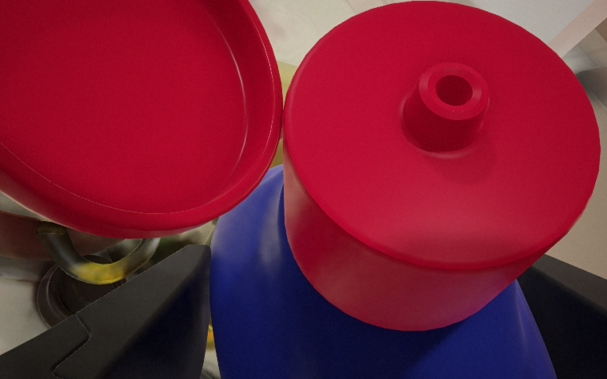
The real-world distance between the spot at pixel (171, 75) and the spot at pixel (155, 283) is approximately 4.7 cm.
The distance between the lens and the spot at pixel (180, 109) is 4.7 cm.
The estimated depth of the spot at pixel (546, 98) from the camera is 4.8 cm.
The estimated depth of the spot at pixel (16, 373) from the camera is 6.0 cm.
